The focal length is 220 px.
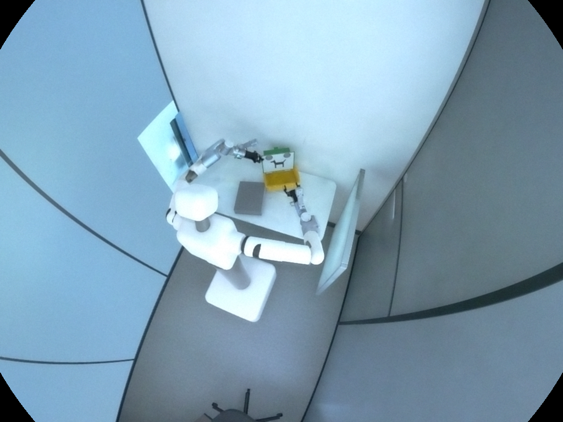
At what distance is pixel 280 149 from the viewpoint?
4.885 ft

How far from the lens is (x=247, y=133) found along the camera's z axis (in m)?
1.554

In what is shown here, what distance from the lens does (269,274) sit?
5.937 feet

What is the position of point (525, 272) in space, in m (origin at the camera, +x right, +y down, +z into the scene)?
(0.512, 0.129, 0.253)

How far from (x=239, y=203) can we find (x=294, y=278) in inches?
37.96

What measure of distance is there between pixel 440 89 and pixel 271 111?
3.243 feet

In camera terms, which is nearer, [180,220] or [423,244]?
[423,244]

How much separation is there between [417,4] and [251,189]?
1.491 m

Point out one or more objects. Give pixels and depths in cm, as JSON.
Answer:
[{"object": "slab", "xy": [247, 190], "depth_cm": 158.7}]

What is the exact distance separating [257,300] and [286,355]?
2.006 feet

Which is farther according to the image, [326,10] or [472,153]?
[326,10]

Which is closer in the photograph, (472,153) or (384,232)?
(472,153)

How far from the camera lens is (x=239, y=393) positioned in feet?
4.970

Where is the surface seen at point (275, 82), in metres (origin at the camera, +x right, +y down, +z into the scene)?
(-0.032, -0.724, 1.114)

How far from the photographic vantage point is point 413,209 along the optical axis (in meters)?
1.031

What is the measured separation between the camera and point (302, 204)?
1.283 meters

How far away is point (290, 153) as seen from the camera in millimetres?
1428

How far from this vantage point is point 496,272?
0.350 meters
